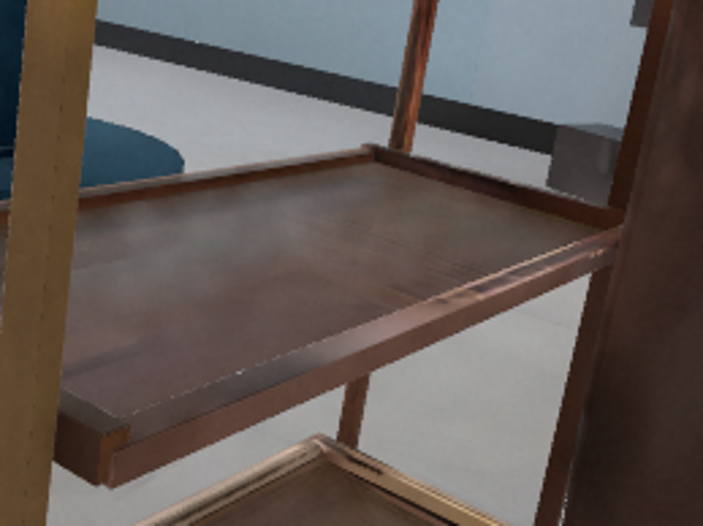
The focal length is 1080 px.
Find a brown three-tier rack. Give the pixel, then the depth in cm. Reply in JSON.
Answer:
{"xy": [196, 296], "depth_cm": 63.6}

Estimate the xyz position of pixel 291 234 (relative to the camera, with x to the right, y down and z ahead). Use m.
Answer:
(-0.044, -0.021, 0.792)

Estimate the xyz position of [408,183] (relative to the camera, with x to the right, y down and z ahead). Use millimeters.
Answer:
(53, -75, 1018)

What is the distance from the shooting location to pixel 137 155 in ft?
5.400

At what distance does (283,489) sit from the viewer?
43.29 inches

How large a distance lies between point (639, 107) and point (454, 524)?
0.445 metres

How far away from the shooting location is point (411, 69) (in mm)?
1064

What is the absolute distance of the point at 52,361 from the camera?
0.415m

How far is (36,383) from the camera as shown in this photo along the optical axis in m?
0.412

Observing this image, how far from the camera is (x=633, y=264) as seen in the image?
27.29 inches

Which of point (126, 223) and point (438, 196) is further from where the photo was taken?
point (438, 196)

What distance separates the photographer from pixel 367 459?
115.6 centimetres

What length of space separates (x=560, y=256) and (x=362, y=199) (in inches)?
7.58

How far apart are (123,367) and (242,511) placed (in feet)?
1.816

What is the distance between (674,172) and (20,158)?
421 mm

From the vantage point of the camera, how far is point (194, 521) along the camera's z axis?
1.013m
